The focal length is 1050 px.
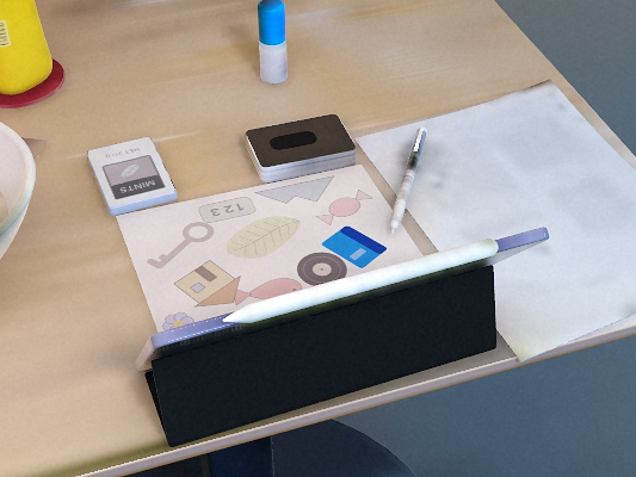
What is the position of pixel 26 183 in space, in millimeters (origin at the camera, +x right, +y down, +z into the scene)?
(-208, -40, 751)

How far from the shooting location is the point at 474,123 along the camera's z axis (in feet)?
3.179

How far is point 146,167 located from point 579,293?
380mm

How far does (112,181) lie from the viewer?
0.897m

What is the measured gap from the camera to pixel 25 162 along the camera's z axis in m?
0.771

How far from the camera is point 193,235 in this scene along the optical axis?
0.857 m

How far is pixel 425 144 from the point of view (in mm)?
946

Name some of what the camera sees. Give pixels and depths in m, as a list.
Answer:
- small bottle [277,60]: 1.007 m
- pen [406,191]: 0.882 m
- small dark box [277,160]: 0.905 m
- black stand [357,313]: 0.709 m
- yellow drink bottle [8,25]: 0.958 m
- small white box [135,166]: 0.913 m

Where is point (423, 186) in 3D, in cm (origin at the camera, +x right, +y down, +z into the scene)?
(9.0, -4.5, 90.1)

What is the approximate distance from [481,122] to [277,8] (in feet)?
0.709

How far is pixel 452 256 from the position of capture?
2.029 ft

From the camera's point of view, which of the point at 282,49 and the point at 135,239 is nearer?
the point at 135,239

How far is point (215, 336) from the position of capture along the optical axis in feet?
2.077

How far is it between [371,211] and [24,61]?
0.367 metres

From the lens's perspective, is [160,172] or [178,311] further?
[160,172]

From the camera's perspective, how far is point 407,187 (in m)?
0.886

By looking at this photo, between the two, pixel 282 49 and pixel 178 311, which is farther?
pixel 282 49
